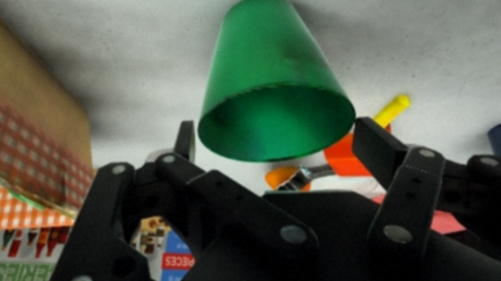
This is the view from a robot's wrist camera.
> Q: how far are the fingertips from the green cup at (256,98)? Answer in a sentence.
From the fingertips, the distance to the green cup at (256,98) comes to 35 millimeters.
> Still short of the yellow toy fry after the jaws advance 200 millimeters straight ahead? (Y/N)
N
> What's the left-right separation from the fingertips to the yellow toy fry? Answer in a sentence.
The left-right offset of the yellow toy fry with respect to the end effector is 134 millimeters right.
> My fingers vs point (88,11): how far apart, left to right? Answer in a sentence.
Compared with the fingertips, point (88,11) sits off to the side by 112 millimeters left.
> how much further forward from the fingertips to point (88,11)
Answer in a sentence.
Along the tool axis, point (88,11) sits beyond the tool tip by 37 millimeters.
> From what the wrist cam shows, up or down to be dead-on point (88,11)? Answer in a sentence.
Per the wrist feed, pointing the jaws at point (88,11) needs a move up.
